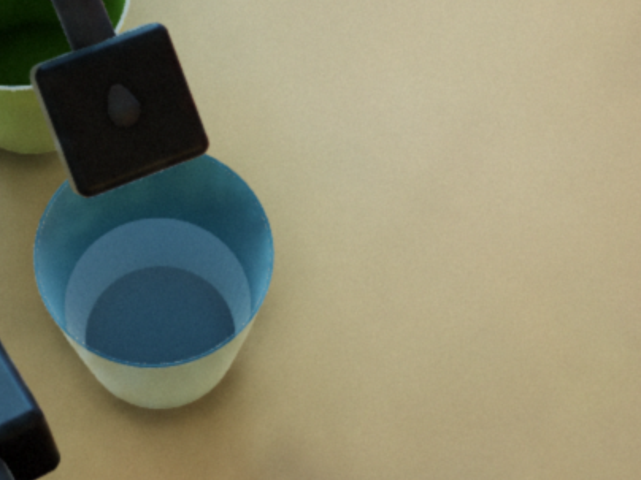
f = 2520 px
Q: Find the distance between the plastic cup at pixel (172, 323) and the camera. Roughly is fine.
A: 86cm.
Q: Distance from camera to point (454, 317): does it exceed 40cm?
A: Yes.
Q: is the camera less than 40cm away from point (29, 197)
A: No.
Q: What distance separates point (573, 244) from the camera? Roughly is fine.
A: 92cm.
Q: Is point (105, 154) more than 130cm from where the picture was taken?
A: No.
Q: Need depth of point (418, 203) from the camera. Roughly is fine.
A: 92cm.
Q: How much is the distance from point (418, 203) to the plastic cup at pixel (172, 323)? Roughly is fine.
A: 11cm.
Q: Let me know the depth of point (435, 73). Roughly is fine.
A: 94cm.
